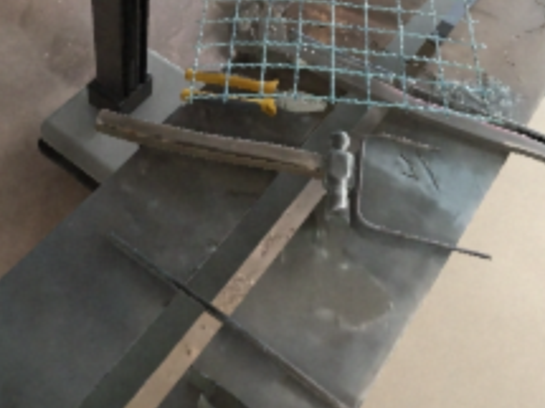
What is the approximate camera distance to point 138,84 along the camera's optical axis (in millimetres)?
1596

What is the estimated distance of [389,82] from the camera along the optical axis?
86.1 cm

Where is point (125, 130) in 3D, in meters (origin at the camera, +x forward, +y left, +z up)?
(0.735, 0.189, 0.095)

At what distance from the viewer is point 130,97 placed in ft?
5.175

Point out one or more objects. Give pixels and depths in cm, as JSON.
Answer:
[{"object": "wooden handled hammer", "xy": [183, 140], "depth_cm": 73.8}]

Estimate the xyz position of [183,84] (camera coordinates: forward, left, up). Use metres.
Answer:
(1.738, 0.265, 0.364)

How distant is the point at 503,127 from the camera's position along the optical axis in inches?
34.11

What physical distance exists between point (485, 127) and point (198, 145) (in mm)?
385

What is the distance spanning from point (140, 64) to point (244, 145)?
35.38 inches

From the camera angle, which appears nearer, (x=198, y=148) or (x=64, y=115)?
(x=198, y=148)

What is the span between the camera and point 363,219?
2.479 ft

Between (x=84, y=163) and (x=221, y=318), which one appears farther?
(x=84, y=163)

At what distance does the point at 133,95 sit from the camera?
158.3cm

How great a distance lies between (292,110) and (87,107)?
99.2cm

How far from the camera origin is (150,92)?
167.4cm

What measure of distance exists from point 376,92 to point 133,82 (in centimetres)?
90.3

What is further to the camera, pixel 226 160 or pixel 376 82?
pixel 376 82

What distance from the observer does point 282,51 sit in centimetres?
83.9
